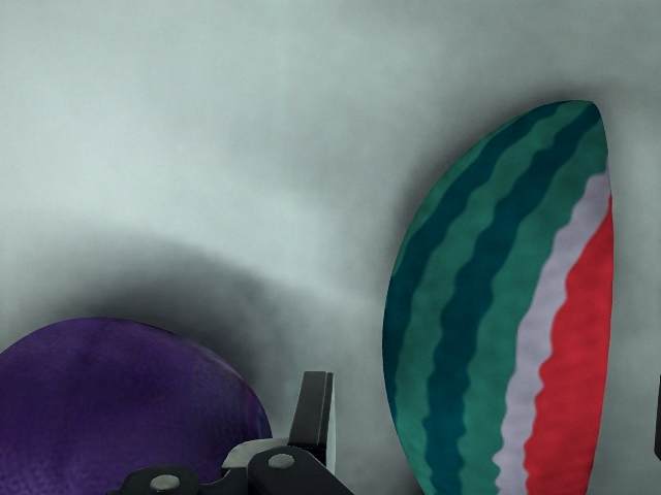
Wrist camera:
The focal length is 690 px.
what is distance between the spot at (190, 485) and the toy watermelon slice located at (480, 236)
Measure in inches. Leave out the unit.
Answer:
3.0
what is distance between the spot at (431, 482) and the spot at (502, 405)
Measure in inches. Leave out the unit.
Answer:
1.4
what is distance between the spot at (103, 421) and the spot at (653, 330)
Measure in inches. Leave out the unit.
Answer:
5.9
